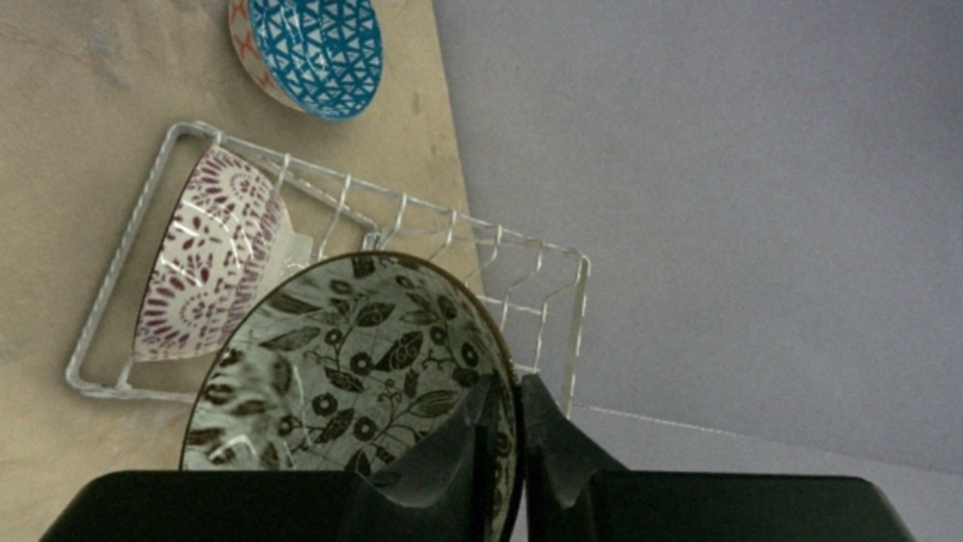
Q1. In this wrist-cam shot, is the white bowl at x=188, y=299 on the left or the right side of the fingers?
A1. The white bowl at x=188, y=299? left.

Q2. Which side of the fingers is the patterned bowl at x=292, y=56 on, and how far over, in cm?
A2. That's 16.9 cm left.

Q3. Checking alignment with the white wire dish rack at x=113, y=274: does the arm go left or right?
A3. Left!

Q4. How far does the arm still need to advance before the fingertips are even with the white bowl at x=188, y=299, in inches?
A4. About 2.4 in along the axis.

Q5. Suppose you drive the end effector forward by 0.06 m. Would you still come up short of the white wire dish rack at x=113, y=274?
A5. Yes

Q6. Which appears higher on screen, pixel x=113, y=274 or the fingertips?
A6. In the picture, pixel x=113, y=274 appears higher than the fingertips.

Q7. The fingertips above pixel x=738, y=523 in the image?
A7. Yes.

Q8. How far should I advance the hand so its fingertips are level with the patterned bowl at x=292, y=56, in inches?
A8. About 11.1 in along the axis.

